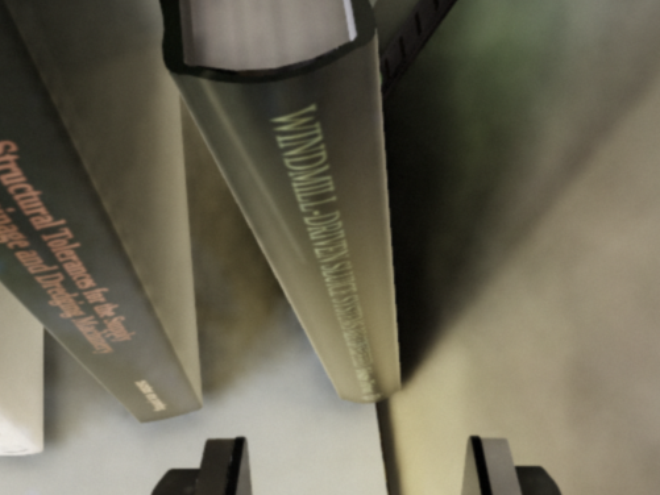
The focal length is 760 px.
1. What distance separates the black book at pixel [310, 73] from the camera? (Unit: mm) Answer in JSON.
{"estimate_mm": 84}
2. What distance separates the spot at pixel [403, 262] from the camera? (Unit: mm) Answer in JSON.
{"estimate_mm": 294}
3. What distance separates the spot at pixel [169, 174] from the camera? (Unit: mm) Answer in JSON.
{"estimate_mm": 233}
4. What distance separates the spot at pixel [286, 421] from the camera? (Unit: mm) Answer in JSON.
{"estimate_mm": 281}
5. What distance separates the spot at pixel [621, 229] from the camera? (Unit: mm) Answer in JSON.
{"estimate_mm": 183}
